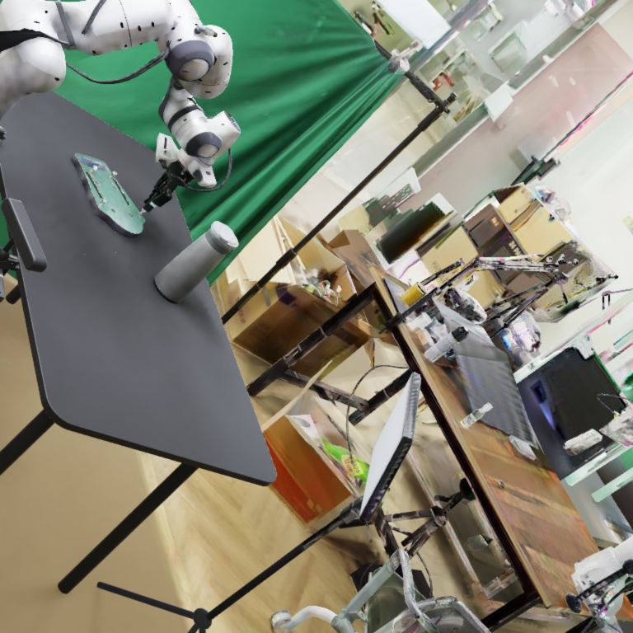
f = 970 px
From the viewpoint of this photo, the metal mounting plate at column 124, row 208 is 2.64 meters away.
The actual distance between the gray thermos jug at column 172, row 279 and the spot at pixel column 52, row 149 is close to 0.50 meters.
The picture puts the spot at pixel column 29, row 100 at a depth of 2.68 meters.
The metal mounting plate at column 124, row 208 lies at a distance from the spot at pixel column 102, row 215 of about 0.11 meters.
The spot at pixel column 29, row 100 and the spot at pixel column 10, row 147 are 0.30 meters apart.
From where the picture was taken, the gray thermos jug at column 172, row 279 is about 2.51 meters away.
